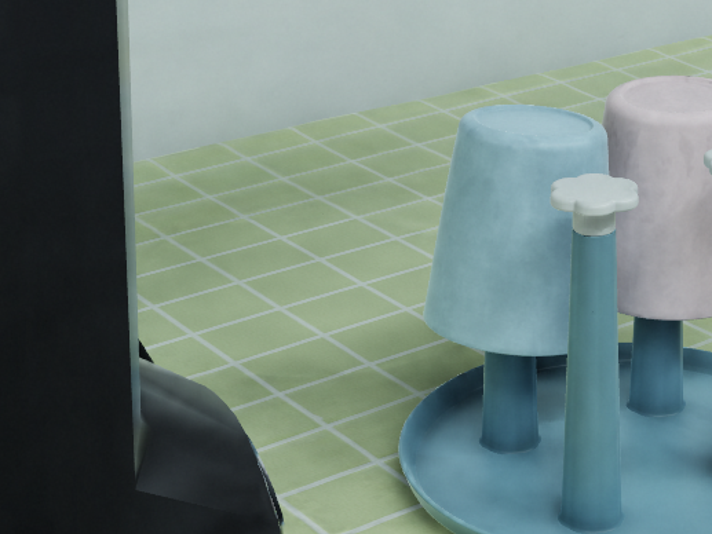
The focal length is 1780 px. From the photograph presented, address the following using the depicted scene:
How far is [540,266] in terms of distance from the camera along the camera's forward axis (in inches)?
26.36

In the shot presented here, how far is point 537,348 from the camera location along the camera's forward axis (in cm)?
67.7

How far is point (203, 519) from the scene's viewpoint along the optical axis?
0.334 meters

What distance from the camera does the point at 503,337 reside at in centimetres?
67.7

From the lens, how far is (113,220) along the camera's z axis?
28.7cm

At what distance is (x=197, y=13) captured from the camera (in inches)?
42.43

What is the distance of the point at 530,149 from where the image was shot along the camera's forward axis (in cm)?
66.1

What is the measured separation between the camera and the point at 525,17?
1.202m

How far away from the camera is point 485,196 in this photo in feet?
2.198
